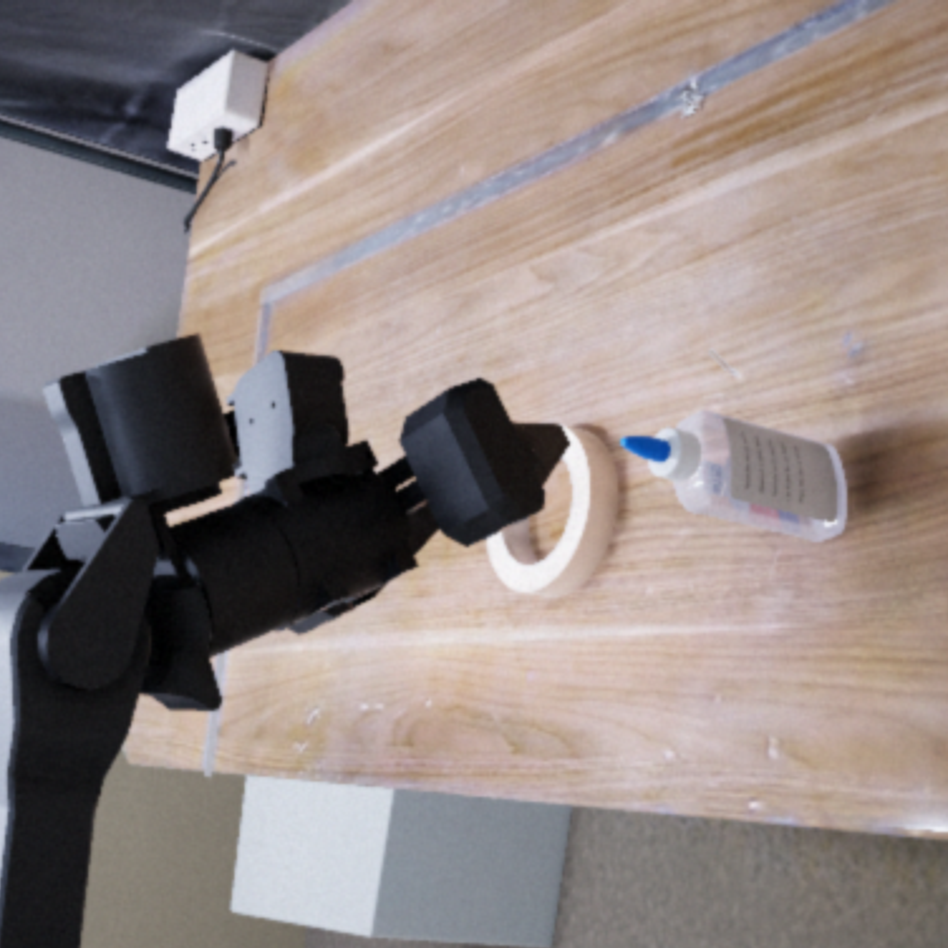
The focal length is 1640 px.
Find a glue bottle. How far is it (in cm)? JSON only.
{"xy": [729, 462], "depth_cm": 86.2}
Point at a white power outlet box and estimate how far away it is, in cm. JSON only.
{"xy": [205, 104], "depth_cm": 172.4}
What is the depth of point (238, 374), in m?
1.638
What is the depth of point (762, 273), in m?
0.999
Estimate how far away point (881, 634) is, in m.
0.866
